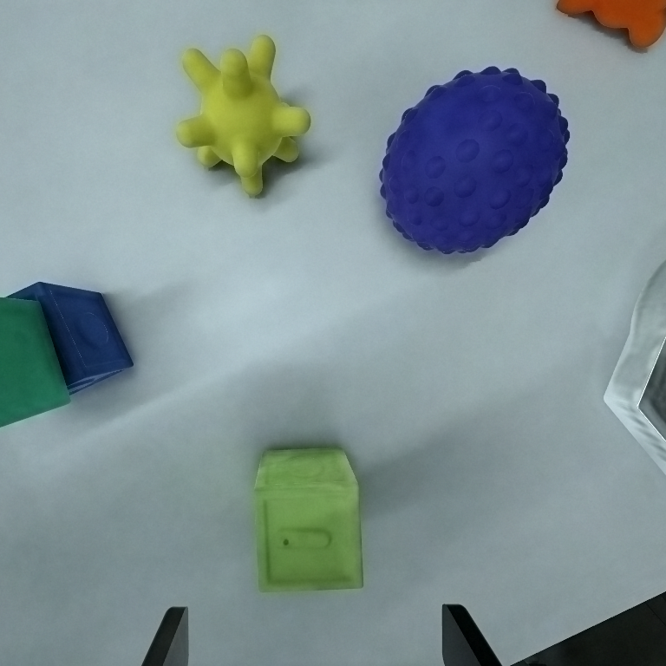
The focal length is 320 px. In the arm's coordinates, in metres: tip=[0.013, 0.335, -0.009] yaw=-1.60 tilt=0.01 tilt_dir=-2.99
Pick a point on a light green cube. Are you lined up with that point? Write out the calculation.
Light green cube: pixel (314, 542)
Spot straight below the gripper: (307, 521)
Offset right in the image ≈ 0.004 m
Offset up in the image ≈ -0.010 m
Image right, in the arm's axes = (cos(yaw), sin(yaw)) = (cos(-1.60), sin(-1.60)) = (-0.029, -1.000)
Image up, in the arm's axes = (-sin(yaw), cos(yaw)) = (1.000, -0.029)
Move = offset right * image right + offset up * image up = 0.004 * (-0.029, -1.000) + (-0.010) * (1.000, -0.029) = (-0.010, -0.004) m
Goal = tip + move = (0.013, 0.335) + (-0.010, -0.004) = (0.003, 0.331) m
Distance to move = sqrt((-0.010)^2 + (-0.004)^2) = 0.011 m
Lined up (within 0.02 m)? 0.011 < 0.02, so yes
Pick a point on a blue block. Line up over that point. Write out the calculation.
Blue block: pixel (103, 352)
Spot straight below the gripper: (307, 521)
Offset right in the image ≈ -0.119 m
Offset up in the image ≈ 0.085 m
Image right, in the arm's axes = (cos(yaw), sin(yaw)) = (cos(-1.60), sin(-1.60)) = (-0.029, -1.000)
Image up, in the arm's axes = (-sin(yaw), cos(yaw)) = (1.000, -0.029)
Move = offset right * image right + offset up * image up = -0.119 * (-0.029, -1.000) + 0.085 * (1.000, -0.029) = (0.088, 0.117) m
Goal = tip + move = (0.013, 0.335) + (0.088, 0.117) = (0.101, 0.452) m
Distance to move = sqrt(0.088^2 + 0.117^2) = 0.146 m
Lined up to begin with (within 0.02 m)? 0.146 >= 0.02, so no
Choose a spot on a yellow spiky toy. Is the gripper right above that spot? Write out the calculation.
Yellow spiky toy: pixel (227, 133)
Spot straight below the gripper: (307, 521)
Offset right in the image ≈ -0.042 m
Offset up in the image ≈ 0.201 m
Image right, in the arm's axes = (cos(yaw), sin(yaw)) = (cos(-1.60), sin(-1.60)) = (-0.029, -1.000)
Image up, in the arm's axes = (-sin(yaw), cos(yaw)) = (1.000, -0.029)
Move = offset right * image right + offset up * image up = -0.042 * (-0.029, -1.000) + 0.201 * (1.000, -0.029) = (0.202, 0.036) m
Goal = tip + move = (0.013, 0.335) + (0.202, 0.036) = (0.215, 0.371) m
Distance to move = sqrt(0.202^2 + 0.036^2) = 0.205 m
Lined up (within 0.02 m)? 0.205 >= 0.02, so no
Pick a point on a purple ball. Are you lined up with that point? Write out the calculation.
Purple ball: pixel (460, 144)
Spot straight below the gripper: (307, 521)
Offset right in the image ≈ 0.063 m
Offset up in the image ≈ 0.176 m
Image right, in the arm's axes = (cos(yaw), sin(yaw)) = (cos(-1.60), sin(-1.60)) = (-0.029, -1.000)
Image up, in the arm's axes = (-sin(yaw), cos(yaw)) = (1.000, -0.029)
Move = offset right * image right + offset up * image up = 0.063 * (-0.029, -1.000) + 0.176 * (1.000, -0.029) = (0.174, -0.068) m
Goal = tip + move = (0.013, 0.335) + (0.174, -0.068) = (0.187, 0.267) m
Distance to move = sqrt(0.174^2 + (-0.068)^2) = 0.187 m
Lined up (within 0.02 m)? 0.187 >= 0.02, so no
